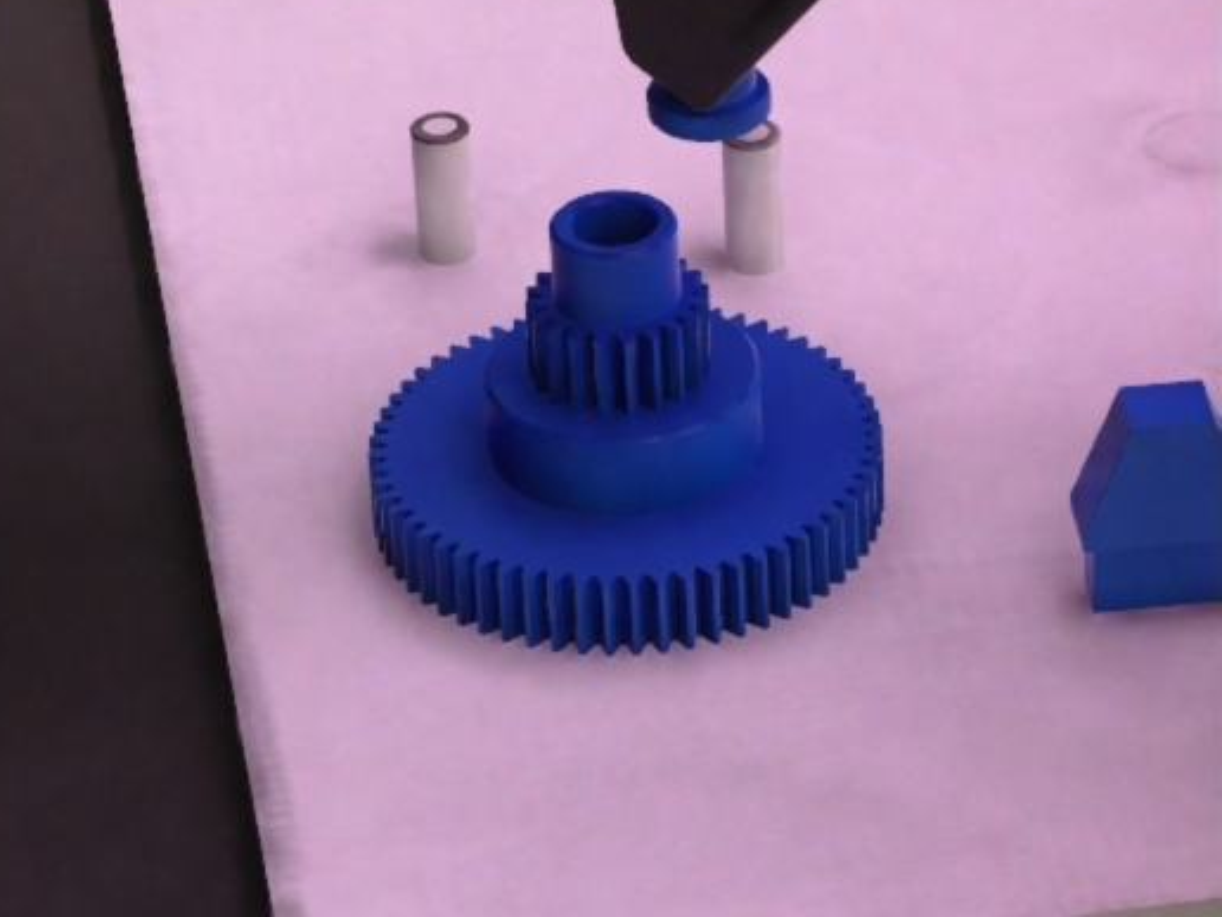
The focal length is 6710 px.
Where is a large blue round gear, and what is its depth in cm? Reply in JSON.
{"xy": [808, 484], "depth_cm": 80.1}
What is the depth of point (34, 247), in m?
0.891
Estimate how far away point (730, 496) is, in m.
0.800
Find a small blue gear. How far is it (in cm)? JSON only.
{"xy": [583, 321], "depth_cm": 79.4}
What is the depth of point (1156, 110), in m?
0.888
